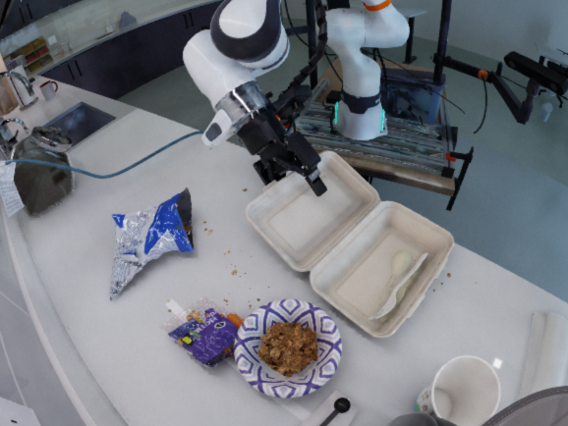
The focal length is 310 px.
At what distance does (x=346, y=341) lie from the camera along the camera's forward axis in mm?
419

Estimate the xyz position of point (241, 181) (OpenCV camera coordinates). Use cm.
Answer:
(-9.7, -7.3, 68.7)

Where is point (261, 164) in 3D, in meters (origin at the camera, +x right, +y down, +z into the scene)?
(-0.040, -0.088, 0.546)

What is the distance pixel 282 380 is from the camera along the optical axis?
379 millimetres

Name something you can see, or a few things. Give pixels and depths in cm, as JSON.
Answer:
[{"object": "purple snack bag", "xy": [207, 329], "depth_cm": 39.9}, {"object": "cream plastic fork", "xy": [390, 304], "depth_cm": 42.7}, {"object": "folded paper towel", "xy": [549, 341], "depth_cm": 34.0}, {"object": "beige takeaway container", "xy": [354, 232], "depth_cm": 50.4}, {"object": "purple patterned paper bowl", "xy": [244, 361], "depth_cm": 37.1}, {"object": "blue silver snack bag", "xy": [146, 227], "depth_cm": 53.7}]

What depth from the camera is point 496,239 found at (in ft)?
4.969

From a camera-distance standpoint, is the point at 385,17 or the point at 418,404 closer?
the point at 418,404

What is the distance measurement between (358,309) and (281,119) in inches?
14.22

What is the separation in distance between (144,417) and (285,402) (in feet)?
0.691

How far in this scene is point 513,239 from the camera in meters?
1.497

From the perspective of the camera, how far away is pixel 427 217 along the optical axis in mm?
1679

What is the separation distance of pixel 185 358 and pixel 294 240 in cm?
26.2

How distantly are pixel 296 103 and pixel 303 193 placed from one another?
163 millimetres

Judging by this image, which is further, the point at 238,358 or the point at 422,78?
the point at 422,78

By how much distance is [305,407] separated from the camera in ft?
1.165

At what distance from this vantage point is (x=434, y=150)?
0.875m

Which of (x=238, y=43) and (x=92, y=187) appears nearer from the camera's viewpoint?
(x=238, y=43)

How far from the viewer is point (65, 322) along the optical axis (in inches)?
17.87
